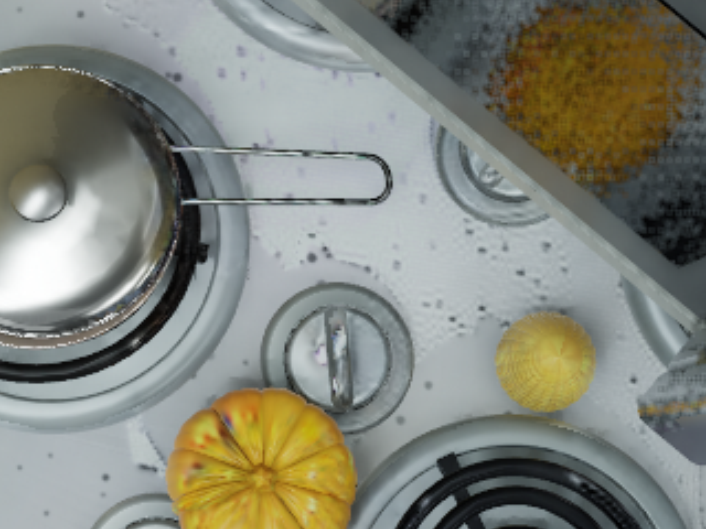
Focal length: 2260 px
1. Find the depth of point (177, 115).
0.778 m.
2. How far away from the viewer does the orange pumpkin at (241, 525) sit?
0.734 m.
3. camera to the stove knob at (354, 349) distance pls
0.775 m.
